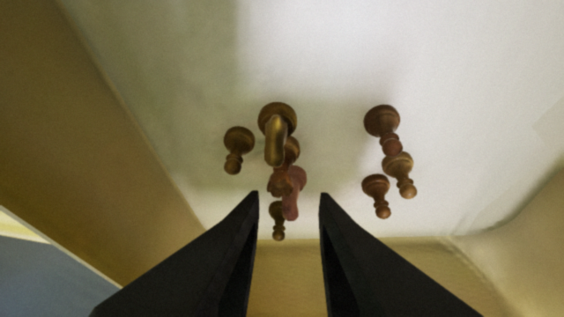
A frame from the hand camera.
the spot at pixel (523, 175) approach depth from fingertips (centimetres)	0.9
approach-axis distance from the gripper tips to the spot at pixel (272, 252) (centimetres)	1.4
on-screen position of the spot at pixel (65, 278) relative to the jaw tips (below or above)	below
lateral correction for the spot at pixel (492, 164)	right
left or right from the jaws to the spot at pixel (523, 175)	right
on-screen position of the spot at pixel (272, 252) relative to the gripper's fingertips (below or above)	below
